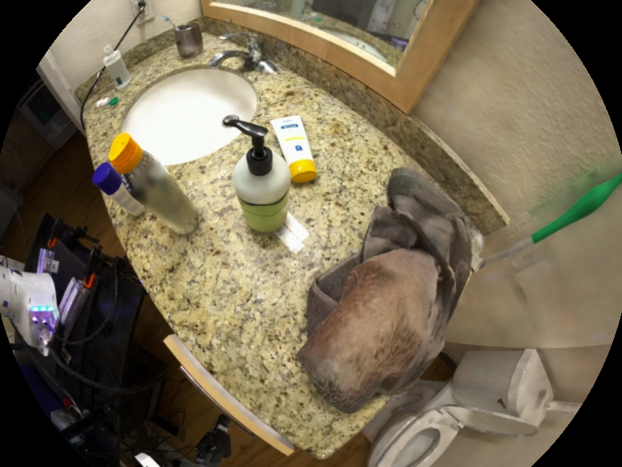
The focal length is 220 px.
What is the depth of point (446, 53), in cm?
21.9
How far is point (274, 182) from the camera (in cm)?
22.3
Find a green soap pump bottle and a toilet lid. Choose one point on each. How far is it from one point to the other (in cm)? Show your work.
Green soap pump bottle: at (262, 203), depth: about 23.3 cm
Toilet lid: at (461, 413), depth: about 54.0 cm
Gap in the image plane: about 102.5 cm
Depth gap = 54.0 - 23.3 = 30.7 cm
Straight-line distance = sqrt(gap in the image plane^2 + depth gap^2) = sqrt(102.5^2 + 30.7^2) = 107.0 cm
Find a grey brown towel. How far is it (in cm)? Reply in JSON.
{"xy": [394, 304], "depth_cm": 20.8}
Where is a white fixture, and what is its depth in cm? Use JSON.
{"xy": [528, 356], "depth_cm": 36.7}
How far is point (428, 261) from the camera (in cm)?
25.6
